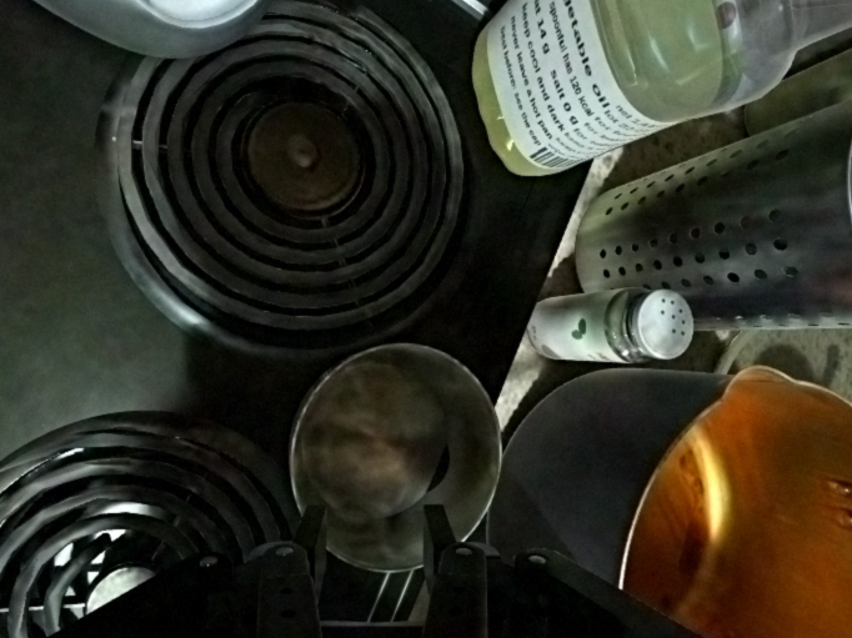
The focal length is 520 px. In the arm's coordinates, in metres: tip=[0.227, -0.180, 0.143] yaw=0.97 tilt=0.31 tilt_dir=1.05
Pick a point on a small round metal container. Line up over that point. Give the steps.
Small round metal container: pixel (370, 452)
Where the gripper would land: (318, 467)
Error right in the picture ≈ 0.029 m
Error up in the picture ≈ 0.007 m
Picture right, in the arm's axes = (cos(yaw), sin(yaw)) = (cos(0.97), sin(0.97)) = (0.565, 0.825)
Picture up, in the arm's axes = (-sin(yaw), cos(yaw)) = (-0.825, 0.565)
Move = error right × picture right + error up × picture up = 0.029 × (0.565, 0.825) + 0.007 × (-0.825, 0.565) = (0.011, 0.028) m
Goal = tip + move = (0.227, -0.180) + (0.011, 0.028) = (0.238, -0.152) m
Length of the move = √(0.011² + 0.028²) = 0.030 m
Lined up to begin with (within 0.02 m)? 0.030 ≥ 0.02, so no
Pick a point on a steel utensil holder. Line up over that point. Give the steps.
Steel utensil holder: pixel (842, 294)
Where the gripper would land: (318, 467)
Error right in the picture ≈ 0.228 m
Error up in the picture ≈ 0.092 m
Picture right, in the arm's axes = (cos(yaw), sin(yaw)) = (cos(0.97), sin(0.97)) = (0.565, 0.825)
Picture up, in the arm's axes = (-sin(yaw), cos(yaw)) = (-0.825, 0.565)
Move = error right × picture right + error up × picture up = 0.228 × (0.565, 0.825) + 0.092 × (-0.825, 0.565) = (0.053, 0.240) m
Goal = tip + move = (0.227, -0.180) + (0.053, 0.240) = (0.280, 0.060) m
Length of the move = √(0.053² + 0.240²) = 0.246 m
Lined up to begin with (within 0.02 m)? 0.246 ≥ 0.02, so no
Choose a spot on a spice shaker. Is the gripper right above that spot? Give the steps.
Spice shaker: pixel (579, 319)
Where the gripper would land: (318, 467)
Error right in the picture ≈ 0.164 m
Error up in the picture ≈ 0.083 m
Picture right, in the arm's axes = (cos(yaw), sin(yaw)) = (cos(0.97), sin(0.97)) = (0.565, 0.825)
Picture up, in the arm's axes = (-sin(yaw), cos(yaw)) = (-0.825, 0.565)
Move = error right × picture right + error up × picture up = 0.164 × (0.565, 0.825) + 0.083 × (-0.825, 0.565) = (0.024, 0.182) m
Goal = tip + move = (0.227, -0.180) + (0.024, 0.182) = (0.251, 0.002) m
Length of the move = √(0.024² + 0.182²) = 0.184 m
Lined up (within 0.02 m)? 0.184 ≥ 0.02, so no
